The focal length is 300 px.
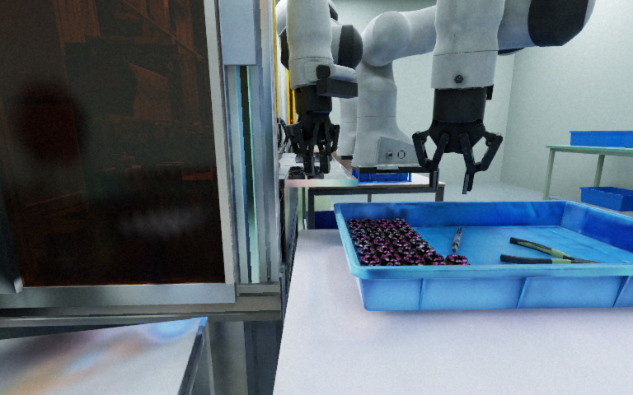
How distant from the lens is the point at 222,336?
614 millimetres

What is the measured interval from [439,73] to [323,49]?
22.5 centimetres

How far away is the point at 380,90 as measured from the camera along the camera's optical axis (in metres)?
0.809

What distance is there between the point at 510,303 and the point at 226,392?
57.4 centimetres

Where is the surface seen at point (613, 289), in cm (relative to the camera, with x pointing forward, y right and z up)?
(39.3, 38.3, -11.9)

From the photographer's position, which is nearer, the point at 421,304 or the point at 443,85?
the point at 421,304

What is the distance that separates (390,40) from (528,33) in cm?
34.1

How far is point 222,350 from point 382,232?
1.338ft

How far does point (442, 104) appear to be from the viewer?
464 mm

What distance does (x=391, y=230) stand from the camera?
0.641 m

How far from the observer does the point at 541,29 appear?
419 millimetres

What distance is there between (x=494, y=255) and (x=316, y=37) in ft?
1.701

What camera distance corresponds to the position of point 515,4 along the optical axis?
42.7cm

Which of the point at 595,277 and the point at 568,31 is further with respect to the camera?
the point at 568,31

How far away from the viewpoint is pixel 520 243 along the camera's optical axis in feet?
1.992

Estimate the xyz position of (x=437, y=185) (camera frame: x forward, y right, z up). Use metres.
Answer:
(0.537, 0.213, 0.021)

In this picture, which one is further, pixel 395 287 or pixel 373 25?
pixel 373 25

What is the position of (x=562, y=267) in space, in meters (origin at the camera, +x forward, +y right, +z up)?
(0.375, 0.303, -0.087)

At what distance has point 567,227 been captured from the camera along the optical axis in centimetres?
71.5

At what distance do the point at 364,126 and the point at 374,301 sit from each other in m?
0.562

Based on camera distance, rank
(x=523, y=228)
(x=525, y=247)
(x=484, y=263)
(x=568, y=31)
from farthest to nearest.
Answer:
(x=523, y=228), (x=525, y=247), (x=484, y=263), (x=568, y=31)

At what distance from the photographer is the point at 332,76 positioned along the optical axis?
53.3 centimetres

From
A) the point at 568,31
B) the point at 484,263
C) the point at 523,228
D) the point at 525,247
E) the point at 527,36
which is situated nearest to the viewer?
the point at 568,31
